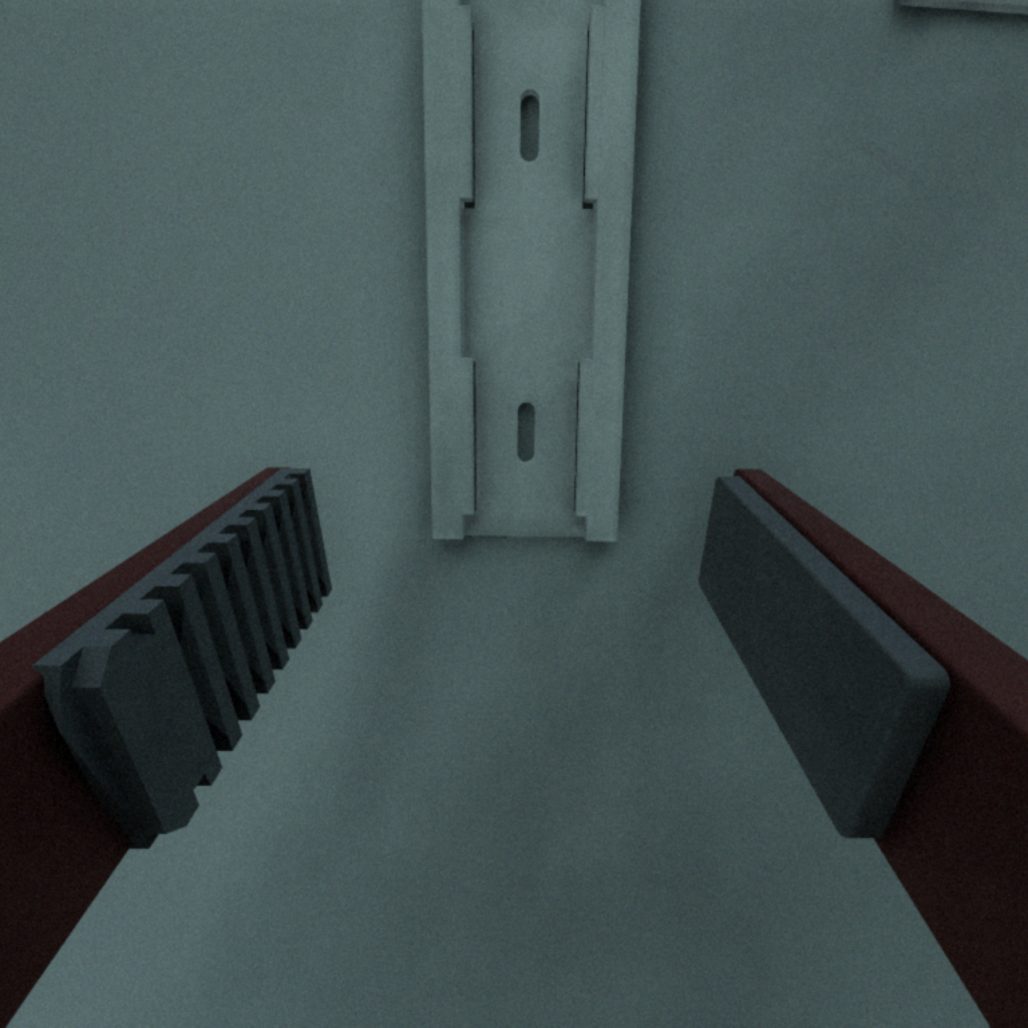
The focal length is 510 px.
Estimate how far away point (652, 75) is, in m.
0.103
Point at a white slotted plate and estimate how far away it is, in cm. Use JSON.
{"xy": [521, 327], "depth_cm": 10.9}
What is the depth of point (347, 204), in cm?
10.8
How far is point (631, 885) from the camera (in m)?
0.135
